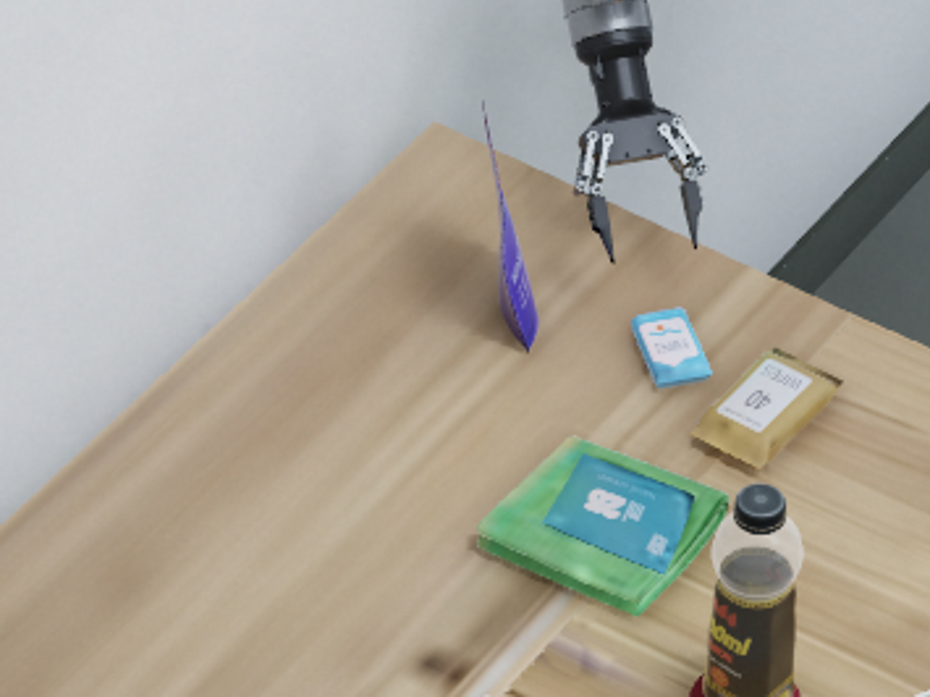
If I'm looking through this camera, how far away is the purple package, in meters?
4.10m

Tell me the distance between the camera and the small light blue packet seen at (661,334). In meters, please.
4.13m

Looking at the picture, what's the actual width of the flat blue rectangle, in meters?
0.11m

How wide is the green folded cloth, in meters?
0.16m

